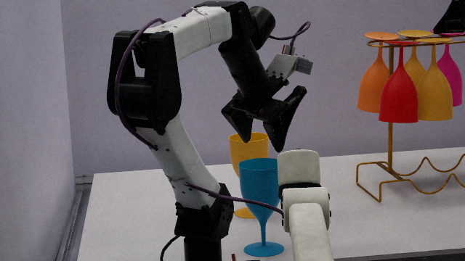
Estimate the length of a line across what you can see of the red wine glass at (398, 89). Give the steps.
Actual span ~ 16.7 cm
Opposite edges: (398, 123), (400, 41)
Apparent span = sqrt((400 - 398)**2 + (123 - 41)**2) = 82 px
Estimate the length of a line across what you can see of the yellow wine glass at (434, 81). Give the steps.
Actual span ~ 17.8 cm
Opposite edges: (434, 37), (434, 121)
Apparent span = 121 - 37 = 84 px
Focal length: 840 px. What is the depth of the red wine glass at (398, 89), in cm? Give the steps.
Distance from the camera = focal length * actual span / apparent span = 840 * 16.7 / 82 = 171.1 cm
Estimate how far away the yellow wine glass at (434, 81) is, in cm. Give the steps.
Distance from the camera = focal length * actual span / apparent span = 840 * 17.8 / 84 = 178.0 cm
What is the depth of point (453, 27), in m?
1.795
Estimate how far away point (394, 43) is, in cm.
170.5
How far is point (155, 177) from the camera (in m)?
2.057
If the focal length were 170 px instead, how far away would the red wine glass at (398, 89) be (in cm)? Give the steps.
Distance from the camera = focal length * actual span / apparent span = 170 * 16.7 / 82 = 34.6 cm
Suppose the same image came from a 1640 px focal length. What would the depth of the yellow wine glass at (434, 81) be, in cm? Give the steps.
Distance from the camera = focal length * actual span / apparent span = 1640 * 17.8 / 84 = 347.5 cm
